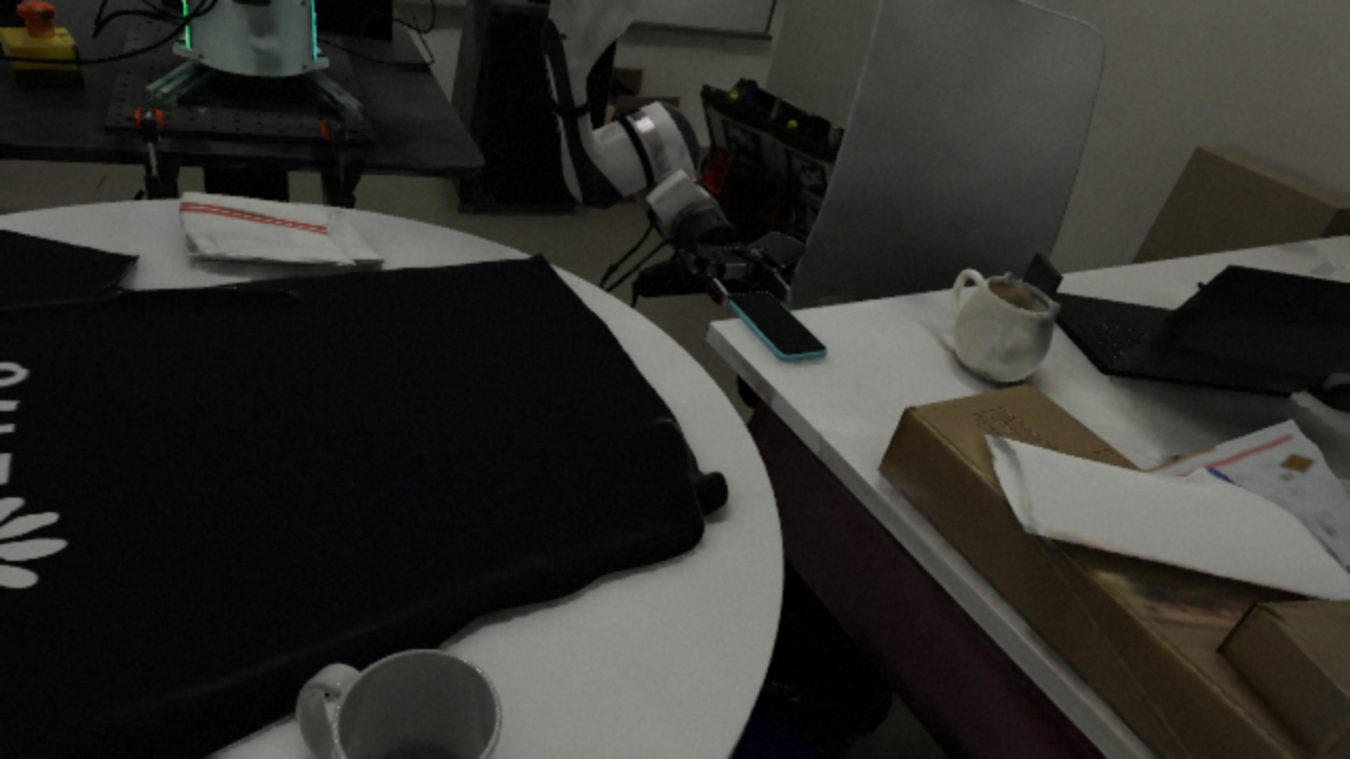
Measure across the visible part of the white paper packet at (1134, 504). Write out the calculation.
Real span ≈ 29.0 cm
Edge pixels: (995, 473), (1330, 548)
Apparent span = sqrt((1330 - 995)^2 + (548 - 473)^2) = 343 px
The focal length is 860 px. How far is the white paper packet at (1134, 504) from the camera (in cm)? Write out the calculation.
Depth = focal length * real span / apparent span = 860 * 29.0 / 343 = 72.7 cm
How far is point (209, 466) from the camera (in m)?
0.66
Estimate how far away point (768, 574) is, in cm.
69.8
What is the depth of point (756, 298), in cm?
108.0
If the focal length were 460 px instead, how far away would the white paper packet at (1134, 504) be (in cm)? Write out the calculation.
Depth = focal length * real span / apparent span = 460 * 29.0 / 343 = 38.9 cm
